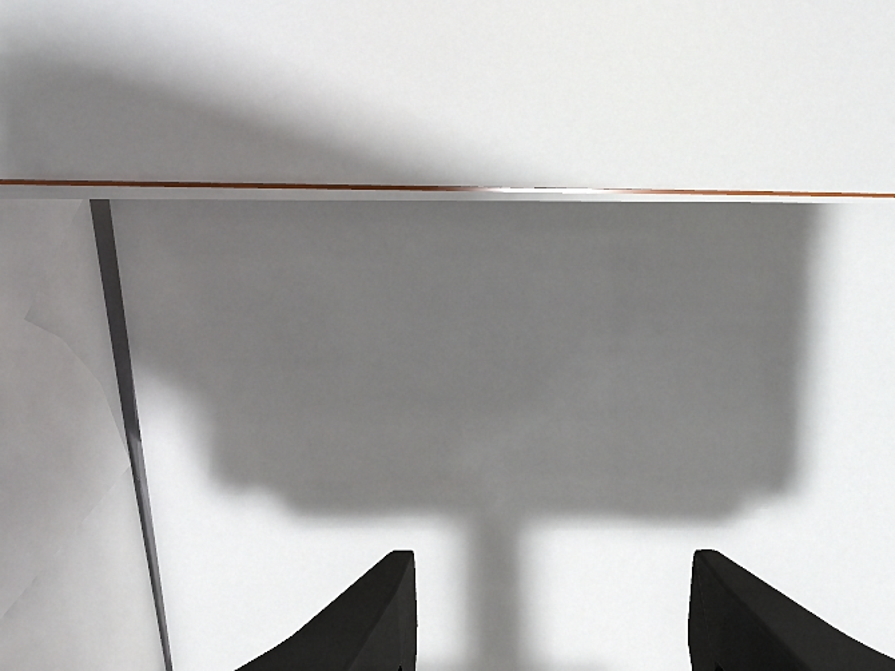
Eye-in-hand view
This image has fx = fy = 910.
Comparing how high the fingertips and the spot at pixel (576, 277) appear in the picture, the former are lower.
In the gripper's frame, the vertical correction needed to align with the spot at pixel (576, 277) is 26 millimetres up.
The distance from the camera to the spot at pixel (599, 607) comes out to 172 millimetres.
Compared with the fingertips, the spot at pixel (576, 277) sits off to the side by 6 millimetres right.
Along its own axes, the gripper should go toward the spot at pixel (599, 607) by 11 millimetres right and 38 millimetres down.
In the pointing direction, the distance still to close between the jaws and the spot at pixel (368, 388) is 48 millimetres.
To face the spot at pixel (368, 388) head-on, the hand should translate 31 millimetres left and 6 millimetres up.
